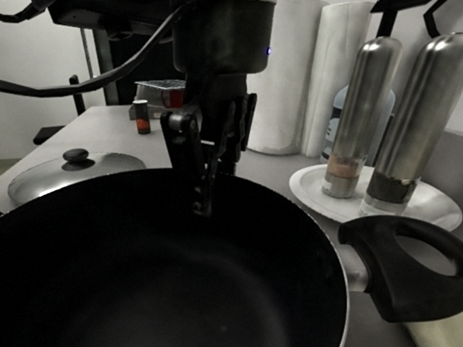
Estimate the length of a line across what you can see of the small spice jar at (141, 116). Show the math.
Actual span: about 7.6 cm
Edge pixels: (140, 107), (144, 134)
Span in the image = sqrt((144 - 140)^2 + (134 - 107)^2) = 27 px
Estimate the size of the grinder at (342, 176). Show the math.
Actual span: about 7.0 cm
Edge pixels: (337, 198), (348, 156)
Span in the image = sqrt((348 - 337)^2 + (198 - 156)^2) = 43 px
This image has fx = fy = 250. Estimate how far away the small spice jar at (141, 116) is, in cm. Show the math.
Distance from the camera = focal length * actual span / span in the image = 250 * 7.6 / 27 = 70.4 cm
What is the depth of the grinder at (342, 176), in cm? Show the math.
Distance from the camera = focal length * actual span / span in the image = 250 * 7.0 / 43 = 40.7 cm
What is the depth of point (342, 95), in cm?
46.4
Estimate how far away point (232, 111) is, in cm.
20.2
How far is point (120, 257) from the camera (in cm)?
29.7
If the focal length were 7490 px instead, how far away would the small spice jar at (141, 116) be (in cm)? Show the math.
Distance from the camera = focal length * actual span / span in the image = 7490 * 7.6 / 27 = 2108.3 cm
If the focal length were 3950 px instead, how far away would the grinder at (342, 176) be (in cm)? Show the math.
Distance from the camera = focal length * actual span / span in the image = 3950 * 7.0 / 43 = 643.0 cm
